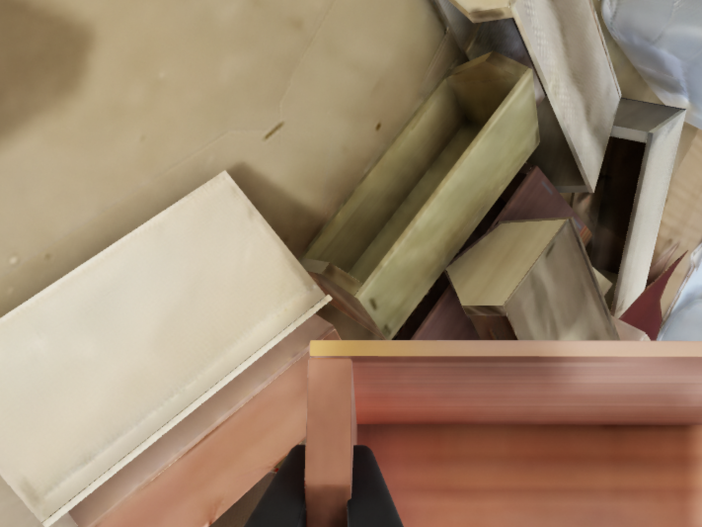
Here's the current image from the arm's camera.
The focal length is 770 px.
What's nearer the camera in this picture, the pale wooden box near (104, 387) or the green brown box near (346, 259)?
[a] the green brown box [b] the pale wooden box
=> b
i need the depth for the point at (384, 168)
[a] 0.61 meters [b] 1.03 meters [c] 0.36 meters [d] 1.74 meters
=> c
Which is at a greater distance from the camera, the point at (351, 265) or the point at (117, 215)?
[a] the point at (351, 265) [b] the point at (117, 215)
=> a
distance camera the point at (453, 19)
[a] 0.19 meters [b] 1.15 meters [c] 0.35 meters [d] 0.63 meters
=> c
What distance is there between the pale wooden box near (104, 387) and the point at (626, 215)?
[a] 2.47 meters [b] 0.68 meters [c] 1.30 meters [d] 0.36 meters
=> d
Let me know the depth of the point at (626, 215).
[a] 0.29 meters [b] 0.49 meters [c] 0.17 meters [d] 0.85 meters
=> b
